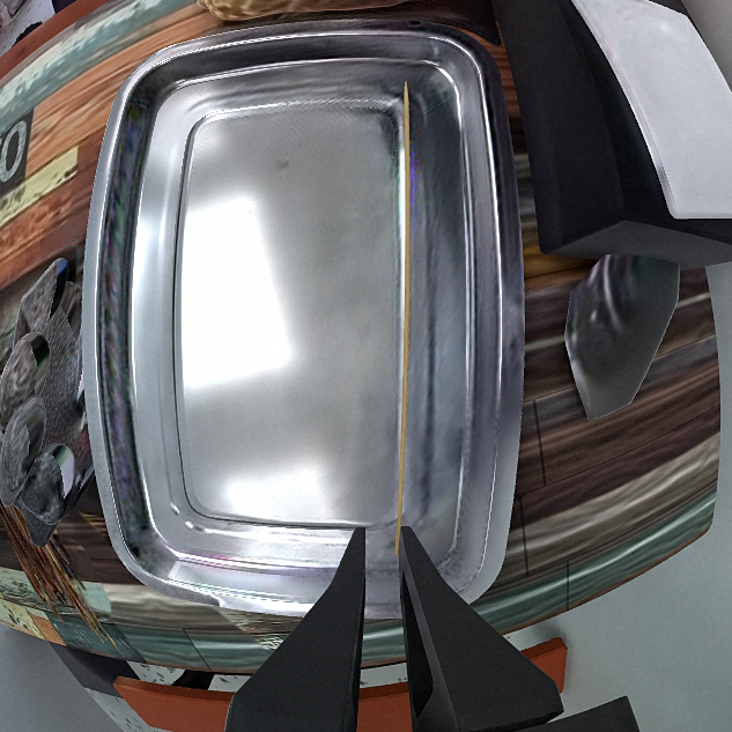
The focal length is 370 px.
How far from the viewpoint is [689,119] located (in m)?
0.090

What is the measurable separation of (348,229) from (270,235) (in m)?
0.036

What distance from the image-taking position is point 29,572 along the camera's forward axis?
0.614 ft

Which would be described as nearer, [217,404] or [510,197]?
[510,197]

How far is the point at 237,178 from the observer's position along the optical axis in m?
0.156

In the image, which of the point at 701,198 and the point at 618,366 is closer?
the point at 701,198

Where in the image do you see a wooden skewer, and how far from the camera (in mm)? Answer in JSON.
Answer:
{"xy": [407, 285], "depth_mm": 159}

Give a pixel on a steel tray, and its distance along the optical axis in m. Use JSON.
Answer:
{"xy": [190, 331], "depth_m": 0.162}

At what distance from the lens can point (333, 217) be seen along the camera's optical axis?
158 millimetres

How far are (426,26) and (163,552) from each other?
0.319 meters

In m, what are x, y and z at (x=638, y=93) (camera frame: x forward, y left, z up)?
(0.090, -0.108, 0.107)

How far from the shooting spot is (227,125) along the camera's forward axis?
15.3 cm

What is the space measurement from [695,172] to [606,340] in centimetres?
8.8

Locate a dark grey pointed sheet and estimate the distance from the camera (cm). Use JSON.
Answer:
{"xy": [613, 339], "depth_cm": 14.9}

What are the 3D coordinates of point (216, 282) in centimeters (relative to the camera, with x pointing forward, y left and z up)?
(16.0, 6.9, 3.8)

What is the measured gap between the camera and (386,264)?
160 millimetres

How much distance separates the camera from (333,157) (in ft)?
0.509

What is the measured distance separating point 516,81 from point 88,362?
272 millimetres

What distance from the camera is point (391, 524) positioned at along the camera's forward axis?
0.565 feet
